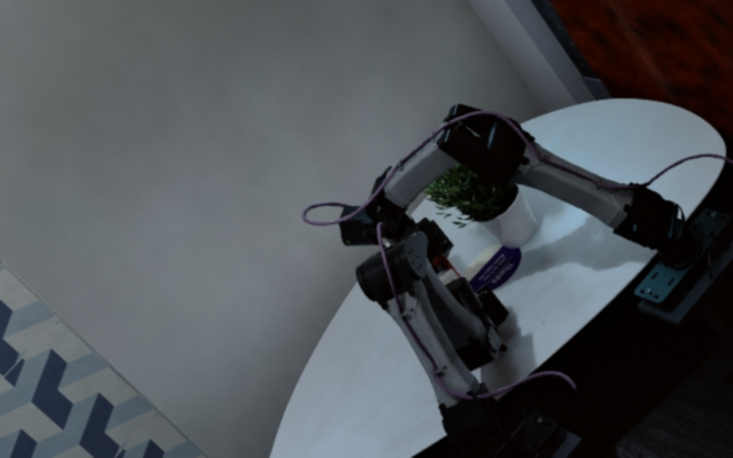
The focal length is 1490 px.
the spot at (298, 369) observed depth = 3.1 metres
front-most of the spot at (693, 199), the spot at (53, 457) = the spot at (53, 457)
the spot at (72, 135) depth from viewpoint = 2.7 metres
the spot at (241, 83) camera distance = 2.9 metres
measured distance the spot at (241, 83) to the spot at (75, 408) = 1.0 metres
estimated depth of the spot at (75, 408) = 2.0 metres
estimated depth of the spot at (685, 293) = 2.5 metres
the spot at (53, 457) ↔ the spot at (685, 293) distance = 1.1 metres
